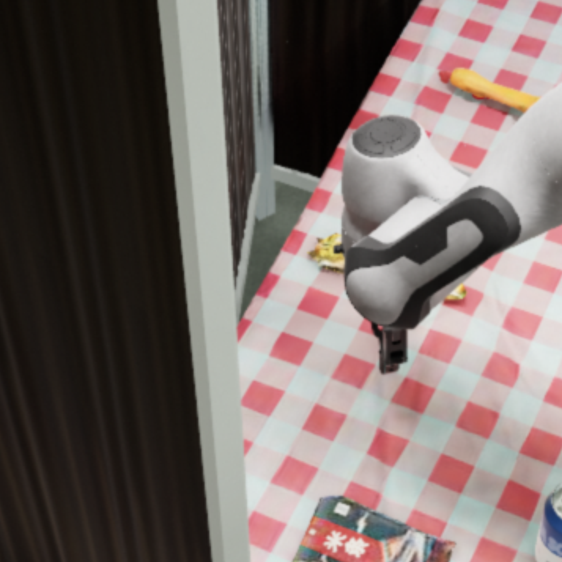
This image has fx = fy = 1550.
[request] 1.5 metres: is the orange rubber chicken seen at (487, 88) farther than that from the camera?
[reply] Yes.
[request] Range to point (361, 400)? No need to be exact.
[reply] 1.8 metres.
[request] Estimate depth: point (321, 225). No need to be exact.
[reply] 2.0 metres.
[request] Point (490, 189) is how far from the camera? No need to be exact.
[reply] 1.3 metres.
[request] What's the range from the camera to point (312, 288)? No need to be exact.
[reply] 1.9 metres.
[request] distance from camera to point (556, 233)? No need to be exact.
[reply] 2.0 metres.
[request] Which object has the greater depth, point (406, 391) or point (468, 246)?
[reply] Point (406, 391).
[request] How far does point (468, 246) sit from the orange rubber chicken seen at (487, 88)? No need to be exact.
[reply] 0.8 metres.
